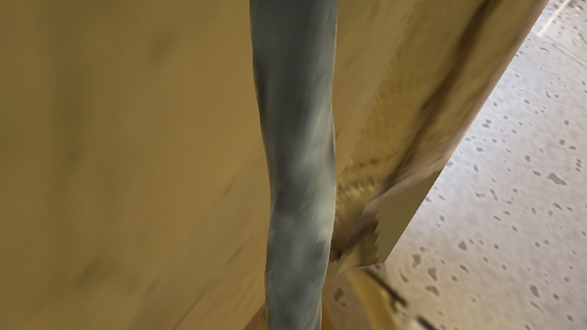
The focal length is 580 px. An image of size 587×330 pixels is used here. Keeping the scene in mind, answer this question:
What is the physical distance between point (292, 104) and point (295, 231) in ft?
0.10

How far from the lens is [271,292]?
130 millimetres

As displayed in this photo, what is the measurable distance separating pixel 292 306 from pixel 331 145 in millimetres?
41

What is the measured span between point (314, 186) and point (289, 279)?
0.03 metres

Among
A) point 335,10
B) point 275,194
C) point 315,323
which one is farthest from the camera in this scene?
point 315,323

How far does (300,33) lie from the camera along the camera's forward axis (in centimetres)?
8.6

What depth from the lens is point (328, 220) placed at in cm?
11.6

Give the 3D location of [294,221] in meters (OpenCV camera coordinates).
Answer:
(0.000, 0.011, 0.112)

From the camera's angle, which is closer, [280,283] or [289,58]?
[289,58]

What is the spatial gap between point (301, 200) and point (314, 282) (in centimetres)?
2.5

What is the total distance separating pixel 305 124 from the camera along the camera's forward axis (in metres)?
0.10

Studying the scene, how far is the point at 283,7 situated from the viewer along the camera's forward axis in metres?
0.08

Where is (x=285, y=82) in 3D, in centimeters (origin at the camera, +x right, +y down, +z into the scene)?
(-0.1, -1.3, 9.2)

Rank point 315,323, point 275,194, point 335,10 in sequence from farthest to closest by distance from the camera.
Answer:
1. point 315,323
2. point 275,194
3. point 335,10

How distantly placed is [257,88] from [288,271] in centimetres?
4.3

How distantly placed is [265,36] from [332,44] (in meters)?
0.01

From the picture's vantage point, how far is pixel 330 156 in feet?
0.35

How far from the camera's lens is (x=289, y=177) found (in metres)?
0.10

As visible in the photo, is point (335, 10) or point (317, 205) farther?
point (317, 205)

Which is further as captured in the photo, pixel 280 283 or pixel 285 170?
pixel 280 283

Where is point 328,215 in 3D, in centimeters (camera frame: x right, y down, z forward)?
(0.7, 1.0, 11.6)

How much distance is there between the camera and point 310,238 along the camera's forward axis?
0.383 feet

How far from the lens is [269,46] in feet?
0.29
